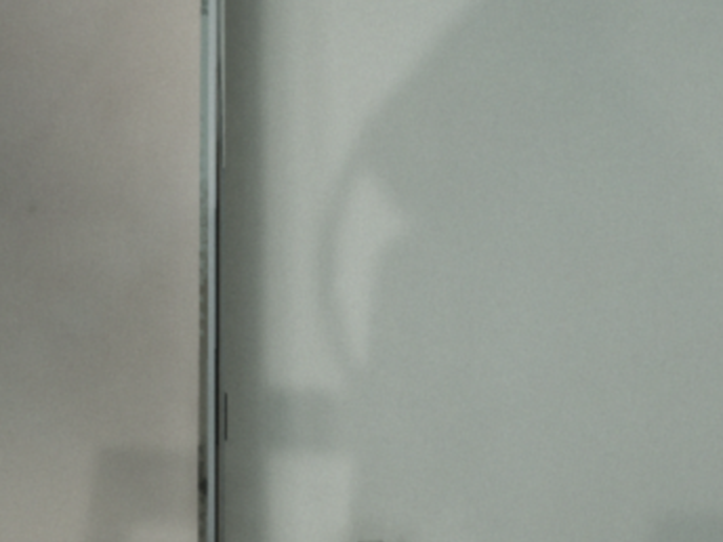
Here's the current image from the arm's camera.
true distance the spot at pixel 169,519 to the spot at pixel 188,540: 0.5 centimetres
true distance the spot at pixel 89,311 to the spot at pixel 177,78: 4.6 centimetres
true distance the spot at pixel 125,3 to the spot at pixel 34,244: 4.9 centimetres
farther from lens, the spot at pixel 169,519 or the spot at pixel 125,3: the spot at pixel 125,3
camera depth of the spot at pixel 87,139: 16.8 centimetres
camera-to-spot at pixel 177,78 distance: 16.5 centimetres
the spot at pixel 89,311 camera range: 16.0 centimetres
